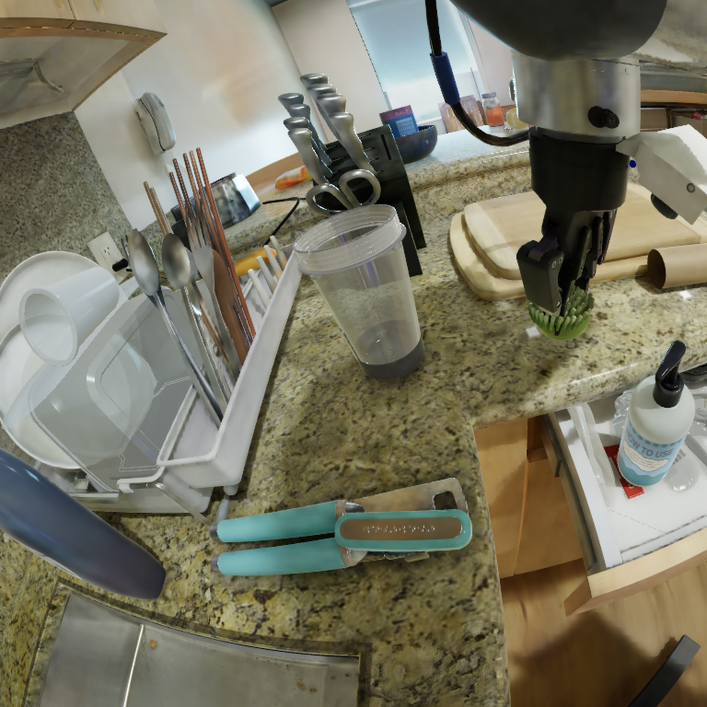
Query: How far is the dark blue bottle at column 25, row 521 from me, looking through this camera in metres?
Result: 0.154 m.
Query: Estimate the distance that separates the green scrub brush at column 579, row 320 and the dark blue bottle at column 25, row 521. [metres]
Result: 0.456 m.
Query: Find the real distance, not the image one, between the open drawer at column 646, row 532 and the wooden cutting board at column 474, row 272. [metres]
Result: 0.377 m.
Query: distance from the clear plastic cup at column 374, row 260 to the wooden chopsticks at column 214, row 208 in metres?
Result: 0.182 m.
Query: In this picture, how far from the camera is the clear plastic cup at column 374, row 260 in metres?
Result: 0.283 m.
